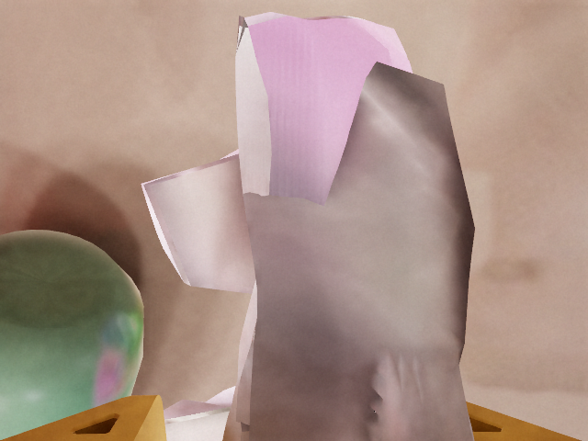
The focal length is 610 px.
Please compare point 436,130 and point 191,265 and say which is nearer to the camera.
Point 436,130.
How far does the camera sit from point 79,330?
Around 22 centimetres.
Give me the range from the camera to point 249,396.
Around 7 centimetres.
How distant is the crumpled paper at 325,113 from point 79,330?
Around 19 centimetres.
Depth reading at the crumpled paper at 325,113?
Around 5 centimetres.
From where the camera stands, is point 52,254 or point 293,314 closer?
Point 293,314.
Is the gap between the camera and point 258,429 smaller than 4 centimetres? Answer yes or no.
No.
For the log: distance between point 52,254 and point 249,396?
Around 20 centimetres.
